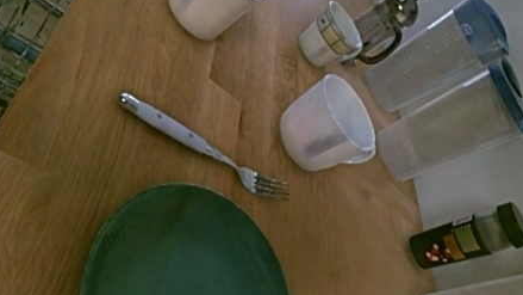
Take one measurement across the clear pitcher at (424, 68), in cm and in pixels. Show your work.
Physical span: about 11.0 cm
Edge pixels: (410, 39), (435, 90)
Span in pixels = sqrt((435 - 410)^2 + (90 - 39)^2) = 57 px
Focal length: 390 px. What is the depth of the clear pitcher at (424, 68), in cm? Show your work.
Distance from the camera = focal length * physical span / span in pixels = 390 * 11.0 / 57 = 75.3 cm
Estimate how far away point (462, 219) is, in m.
0.590
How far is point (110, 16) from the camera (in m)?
0.369
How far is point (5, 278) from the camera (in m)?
0.227
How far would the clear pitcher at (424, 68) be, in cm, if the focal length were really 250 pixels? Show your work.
Distance from the camera = focal length * physical span / span in pixels = 250 * 11.0 / 57 = 48.2 cm
